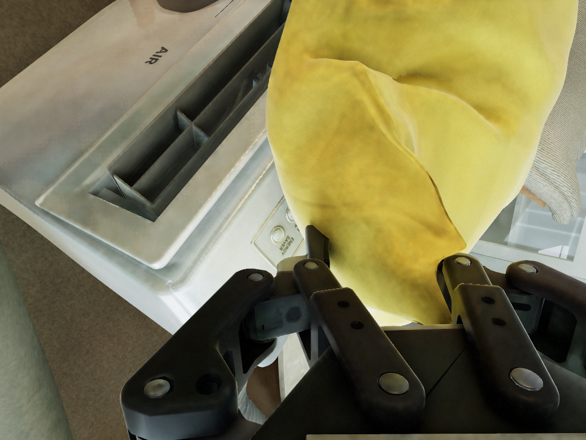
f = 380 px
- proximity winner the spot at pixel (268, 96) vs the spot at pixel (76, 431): spot at pixel (268, 96)
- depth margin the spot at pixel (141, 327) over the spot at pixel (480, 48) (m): 1.02
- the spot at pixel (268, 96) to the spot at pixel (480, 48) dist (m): 0.12
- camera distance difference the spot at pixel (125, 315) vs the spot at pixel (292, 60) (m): 0.97
